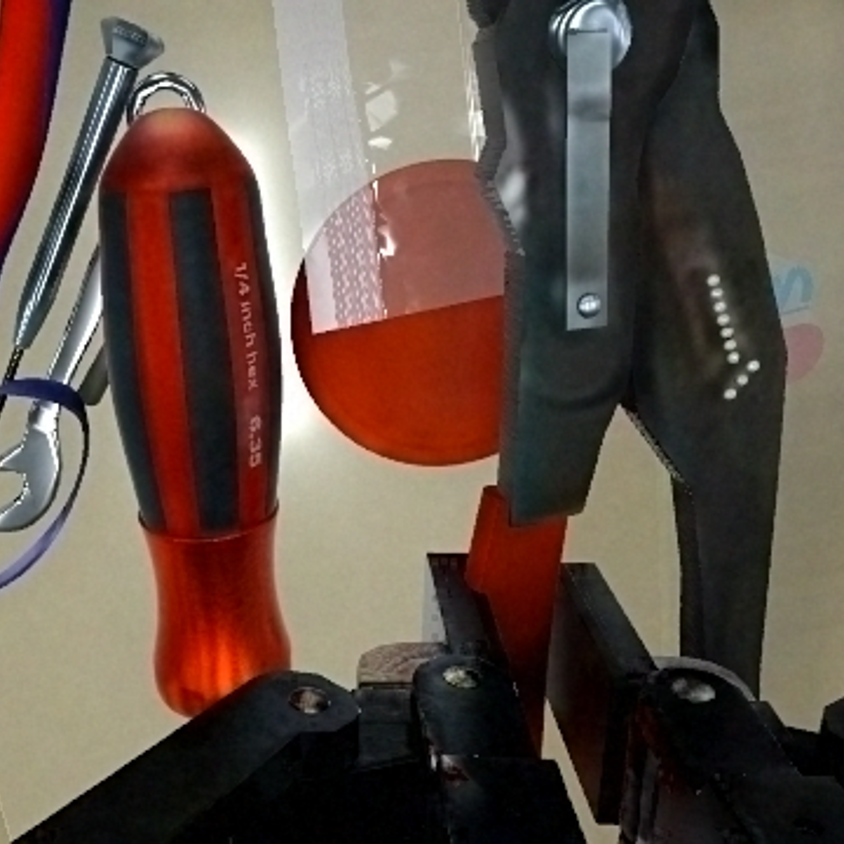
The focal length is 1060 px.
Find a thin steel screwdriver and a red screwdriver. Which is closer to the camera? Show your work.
Thin steel screwdriver: pixel (52, 256), depth: about 19.8 cm
Red screwdriver: pixel (195, 235), depth: about 16.9 cm
Comparison: 16.9 < 19.8
Answer: red screwdriver
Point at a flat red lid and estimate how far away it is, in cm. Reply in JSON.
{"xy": [444, 399], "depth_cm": 20.8}
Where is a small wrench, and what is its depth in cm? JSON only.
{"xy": [22, 512], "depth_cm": 21.4}
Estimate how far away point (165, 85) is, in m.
0.194
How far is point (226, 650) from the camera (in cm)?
20.0
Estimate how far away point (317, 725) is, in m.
0.114
